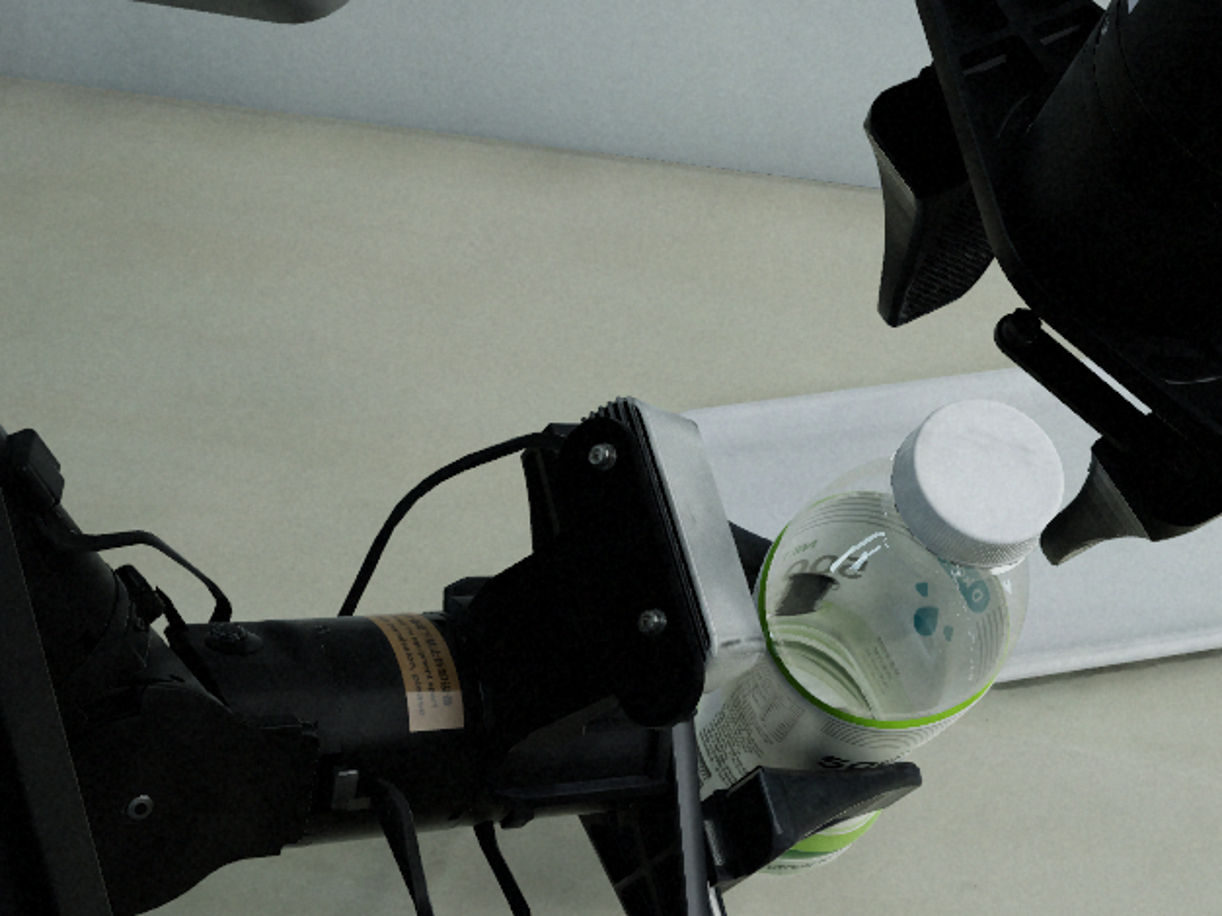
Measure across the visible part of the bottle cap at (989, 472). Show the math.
Real size: about 4.1 cm
Edges: (921, 541), (1038, 424)
Size in the image = sqrt((1038 - 921)^2 + (541 - 424)^2) = 165 px
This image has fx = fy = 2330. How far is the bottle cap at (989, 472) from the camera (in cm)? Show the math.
Distance = focal length * real size / size in the image = 2330 * 4.1 / 165 = 57.9 cm
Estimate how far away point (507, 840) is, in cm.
78.7
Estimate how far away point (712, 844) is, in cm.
62.2
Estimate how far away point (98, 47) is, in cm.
125.7
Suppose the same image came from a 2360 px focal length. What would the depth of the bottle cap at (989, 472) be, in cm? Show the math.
Distance = focal length * real size / size in the image = 2360 * 4.1 / 165 = 58.6 cm
